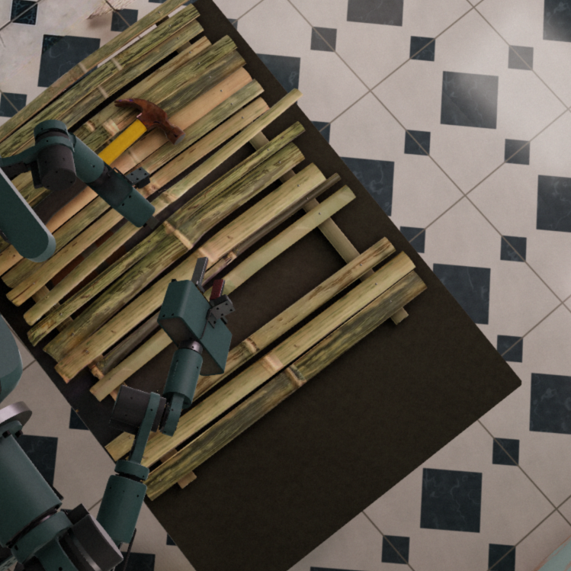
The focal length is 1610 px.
How far does the split bamboo @ (273, 211) sit from the spot at pixel (147, 283)?
A. 0.25 m B. 0.54 m C. 0.80 m D. 0.37 m
=> A
Straight-line distance, the bamboo slat @ (216, 158) to the spot at pixel (188, 299)?
A. 0.32 m B. 0.61 m
=> A
Is the spot at pixel (486, 264) set back farther from the camera than the spot at pixel (147, 283)?
A. No B. Yes
=> B
What depth does the camera see the split bamboo @ (273, 211) at?
A. 1.93 m B. 1.34 m C. 0.93 m D. 2.78 m
=> D
Looking from the camera, how much further away is the spot at pixel (348, 137) than the bamboo slat @ (216, 158)?
A. 0.39 m B. 0.70 m
=> B
Which one is closer to the lens, the spot at pixel (101, 340) or the spot at pixel (506, 302), in this image?
A. the spot at pixel (506, 302) B. the spot at pixel (101, 340)
=> B
